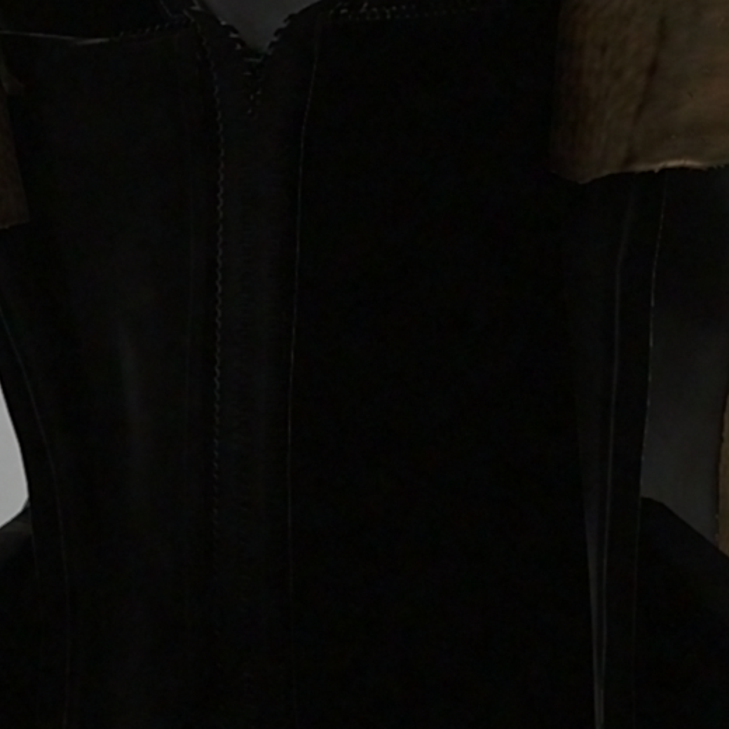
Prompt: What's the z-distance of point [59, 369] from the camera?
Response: 113 mm or so.

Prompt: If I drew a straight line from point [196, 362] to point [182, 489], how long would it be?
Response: That's roughly 15 mm.

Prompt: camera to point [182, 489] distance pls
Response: The camera is 94 mm from point [182, 489].

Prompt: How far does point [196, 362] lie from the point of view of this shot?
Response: That's 91 mm.

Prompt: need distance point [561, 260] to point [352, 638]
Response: Looks like 50 mm.

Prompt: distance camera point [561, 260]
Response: Looks like 103 mm.

